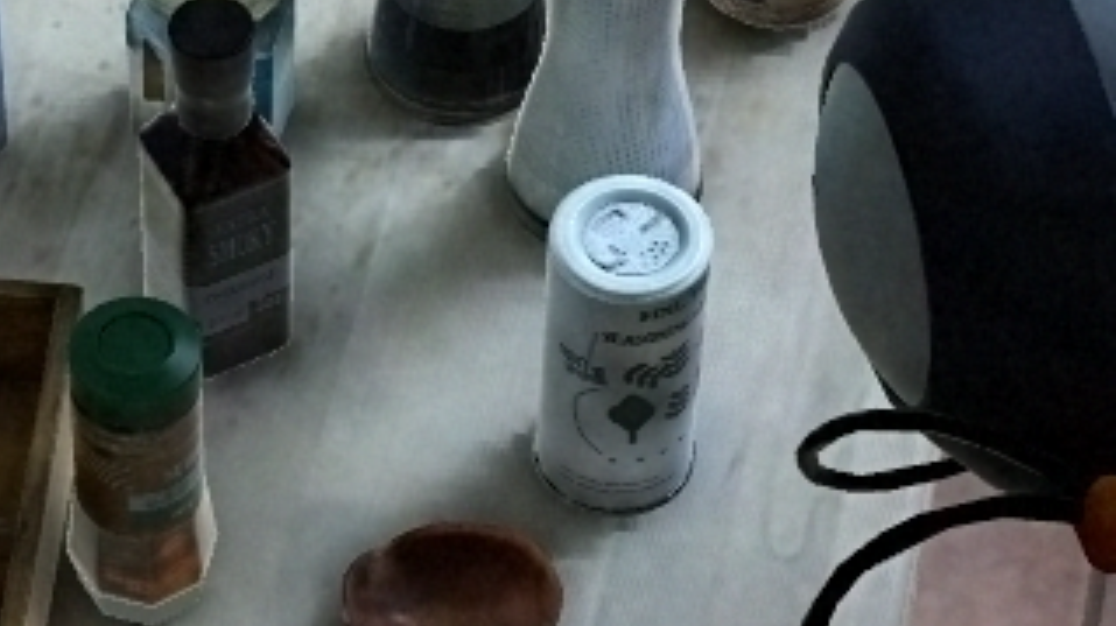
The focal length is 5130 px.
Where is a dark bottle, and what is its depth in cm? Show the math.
Pixel: (236, 197)
Edge pixels: (143, 232), (289, 232)
Apparent size = 289 − 143 = 146 px
Physical size ≈ 4.9 cm
Depth = focal length × physical size ÷ apparent size = 5130 × 4.9 ÷ 146 = 172.2 cm
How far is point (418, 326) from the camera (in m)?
1.691
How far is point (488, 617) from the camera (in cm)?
160.9
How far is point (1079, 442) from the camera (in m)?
0.962
